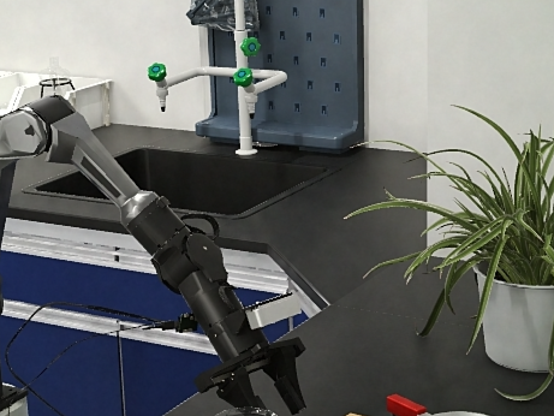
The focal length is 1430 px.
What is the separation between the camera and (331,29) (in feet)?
10.50

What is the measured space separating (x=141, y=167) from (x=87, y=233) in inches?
19.99

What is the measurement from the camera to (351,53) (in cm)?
319.0

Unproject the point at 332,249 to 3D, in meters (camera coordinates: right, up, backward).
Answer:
(0.097, -0.073, -2.519)

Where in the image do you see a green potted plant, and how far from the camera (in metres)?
(514, 279), 1.967 metres

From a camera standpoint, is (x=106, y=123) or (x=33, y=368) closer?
(x=33, y=368)

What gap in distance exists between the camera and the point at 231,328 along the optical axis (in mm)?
1700

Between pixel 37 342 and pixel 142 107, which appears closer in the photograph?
pixel 37 342

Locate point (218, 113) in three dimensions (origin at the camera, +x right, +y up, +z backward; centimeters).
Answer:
(-14.0, 22.5, -340.4)

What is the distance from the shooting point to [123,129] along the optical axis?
3.53 m

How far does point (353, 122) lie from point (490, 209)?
1268 millimetres

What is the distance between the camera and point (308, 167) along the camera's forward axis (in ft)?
10.19

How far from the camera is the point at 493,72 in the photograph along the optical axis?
2328mm

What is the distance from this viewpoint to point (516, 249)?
1964mm

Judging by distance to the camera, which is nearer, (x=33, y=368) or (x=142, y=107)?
(x=33, y=368)

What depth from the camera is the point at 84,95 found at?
348.6 cm

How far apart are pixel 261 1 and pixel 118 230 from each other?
787mm

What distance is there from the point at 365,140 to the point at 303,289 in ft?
3.09
